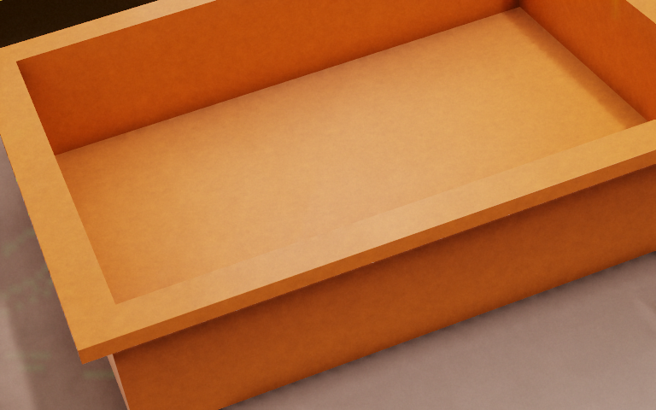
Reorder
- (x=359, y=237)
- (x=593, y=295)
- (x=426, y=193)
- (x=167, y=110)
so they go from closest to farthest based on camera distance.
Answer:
(x=359, y=237) → (x=593, y=295) → (x=426, y=193) → (x=167, y=110)

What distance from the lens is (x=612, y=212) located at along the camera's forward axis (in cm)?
71.3

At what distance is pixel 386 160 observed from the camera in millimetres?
830

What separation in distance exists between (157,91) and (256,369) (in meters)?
0.258

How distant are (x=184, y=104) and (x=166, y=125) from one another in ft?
0.054

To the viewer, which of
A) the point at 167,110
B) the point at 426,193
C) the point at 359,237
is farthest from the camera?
the point at 167,110

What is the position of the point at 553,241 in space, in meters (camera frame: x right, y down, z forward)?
(0.107, 0.017, 0.709)

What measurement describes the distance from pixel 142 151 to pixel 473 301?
0.255 meters

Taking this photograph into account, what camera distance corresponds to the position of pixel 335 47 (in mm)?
917

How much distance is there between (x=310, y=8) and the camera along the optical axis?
89.6 centimetres

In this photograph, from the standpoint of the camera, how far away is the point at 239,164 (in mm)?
849

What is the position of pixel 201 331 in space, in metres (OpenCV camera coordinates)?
(-0.056, 0.056, 0.664)

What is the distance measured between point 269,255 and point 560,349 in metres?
0.143

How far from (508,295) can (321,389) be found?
0.102m

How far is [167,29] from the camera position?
87.1 centimetres

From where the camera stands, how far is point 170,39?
875 millimetres

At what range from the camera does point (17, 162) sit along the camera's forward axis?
758 millimetres

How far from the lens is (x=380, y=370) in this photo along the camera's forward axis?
69.7cm

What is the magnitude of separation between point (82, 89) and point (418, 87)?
0.649 ft

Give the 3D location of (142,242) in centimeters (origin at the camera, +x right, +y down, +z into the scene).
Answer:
(-10.0, 2.0, 80.2)

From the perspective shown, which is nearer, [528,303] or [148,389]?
[148,389]

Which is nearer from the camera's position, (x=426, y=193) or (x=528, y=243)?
(x=528, y=243)
